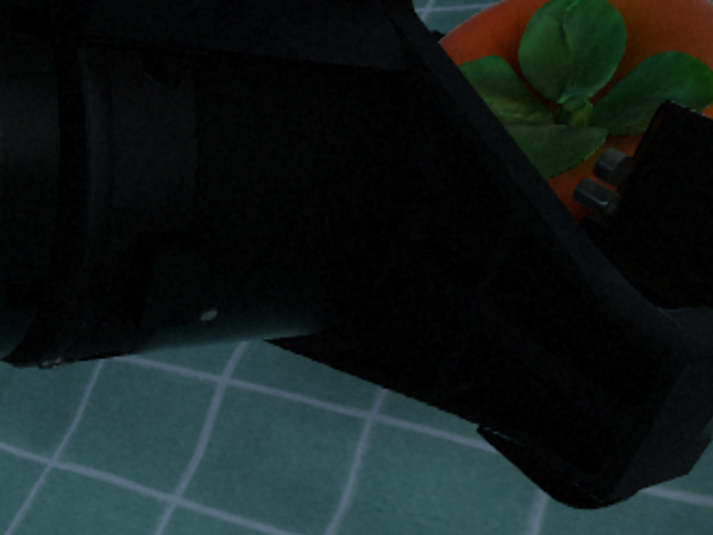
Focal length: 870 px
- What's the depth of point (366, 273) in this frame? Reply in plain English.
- It's roughly 5.0 inches from the lens.
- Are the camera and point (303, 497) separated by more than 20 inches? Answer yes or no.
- no
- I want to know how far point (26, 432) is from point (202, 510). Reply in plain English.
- 2.9 inches or so.
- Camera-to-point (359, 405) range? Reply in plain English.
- Looks like 9.4 inches.
